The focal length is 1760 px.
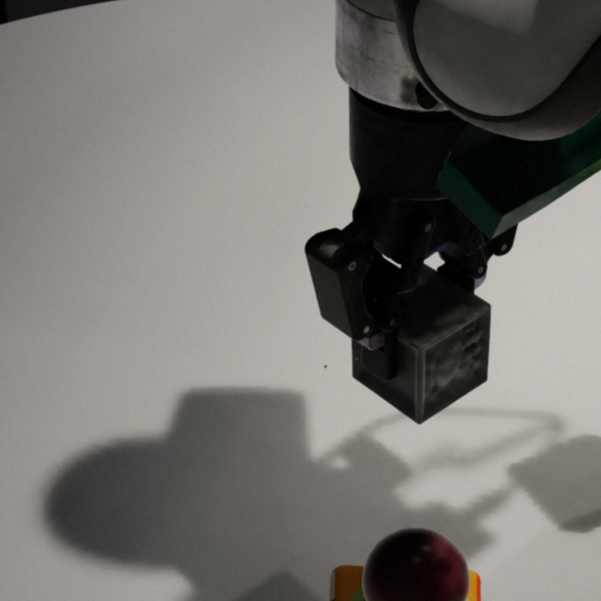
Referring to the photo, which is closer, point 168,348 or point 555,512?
point 555,512

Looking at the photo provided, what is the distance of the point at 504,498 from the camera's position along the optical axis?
105.7cm

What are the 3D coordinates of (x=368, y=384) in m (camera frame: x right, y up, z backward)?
(0.037, -0.046, -0.964)

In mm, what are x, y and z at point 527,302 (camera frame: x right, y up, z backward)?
(155, -1, -1200)

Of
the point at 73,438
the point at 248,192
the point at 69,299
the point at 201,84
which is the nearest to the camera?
the point at 73,438

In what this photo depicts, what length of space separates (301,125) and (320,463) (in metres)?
0.375

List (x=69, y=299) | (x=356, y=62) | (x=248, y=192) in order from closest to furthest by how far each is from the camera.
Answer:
(x=356, y=62), (x=69, y=299), (x=248, y=192)

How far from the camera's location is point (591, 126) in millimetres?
806

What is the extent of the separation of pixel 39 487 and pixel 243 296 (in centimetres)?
21.8

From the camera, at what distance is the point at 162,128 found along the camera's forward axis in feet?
4.511

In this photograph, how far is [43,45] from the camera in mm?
1476

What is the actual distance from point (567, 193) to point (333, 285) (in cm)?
47.1

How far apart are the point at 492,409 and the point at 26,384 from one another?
30.2cm

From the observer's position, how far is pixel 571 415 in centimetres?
111.2

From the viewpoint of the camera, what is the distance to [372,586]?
85.3 centimetres

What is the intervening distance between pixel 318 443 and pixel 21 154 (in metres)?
0.394

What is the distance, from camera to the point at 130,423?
1114mm

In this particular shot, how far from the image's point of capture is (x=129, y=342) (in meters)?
1.175

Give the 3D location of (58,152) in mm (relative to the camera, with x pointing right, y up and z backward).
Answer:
(-186, 114, -1352)

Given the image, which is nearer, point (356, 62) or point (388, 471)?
point (356, 62)

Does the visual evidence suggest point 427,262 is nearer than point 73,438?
No

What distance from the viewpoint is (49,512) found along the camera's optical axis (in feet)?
3.459

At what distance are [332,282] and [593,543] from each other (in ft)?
0.882
